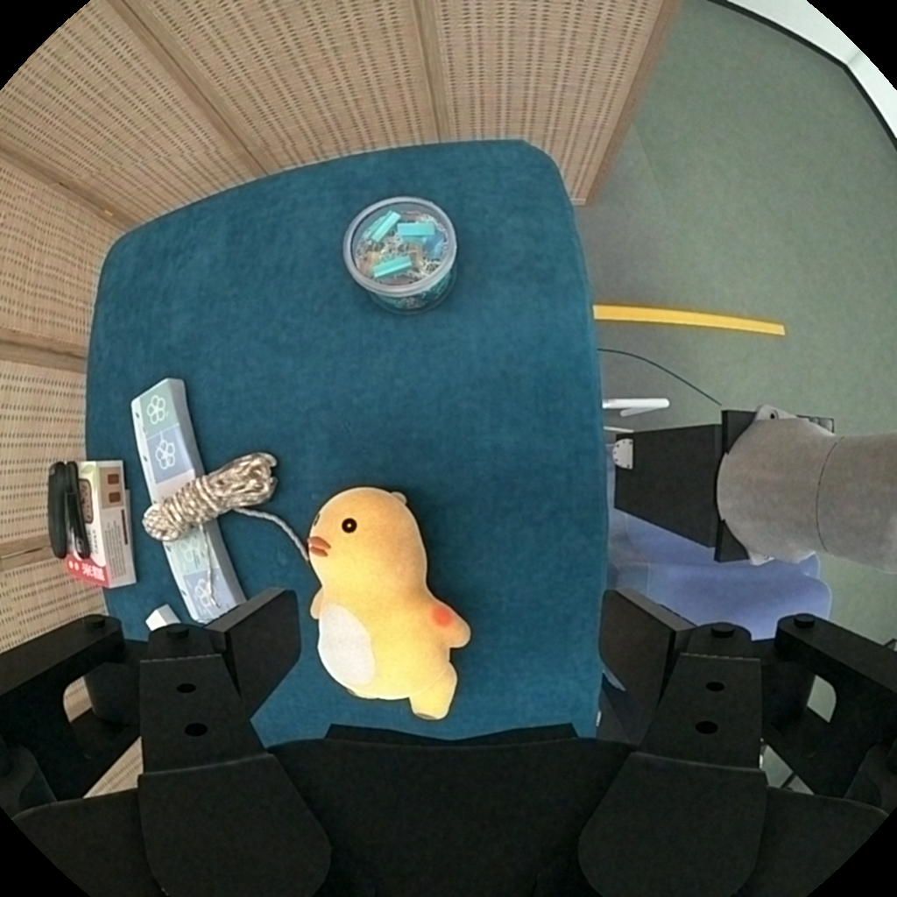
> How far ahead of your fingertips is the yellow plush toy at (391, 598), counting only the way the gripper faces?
around 19.6 cm
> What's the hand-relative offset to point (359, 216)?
left by 8.3 cm, up by 27.9 cm, forward by 19.6 cm
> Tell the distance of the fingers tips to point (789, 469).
around 34.7 cm
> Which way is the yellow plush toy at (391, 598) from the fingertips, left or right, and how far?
left by 4.6 cm
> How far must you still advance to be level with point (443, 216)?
around 19.3 cm
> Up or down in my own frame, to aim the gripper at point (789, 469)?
up
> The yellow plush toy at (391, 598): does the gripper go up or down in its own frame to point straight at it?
down
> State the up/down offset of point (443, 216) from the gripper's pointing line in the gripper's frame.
up by 27.1 cm
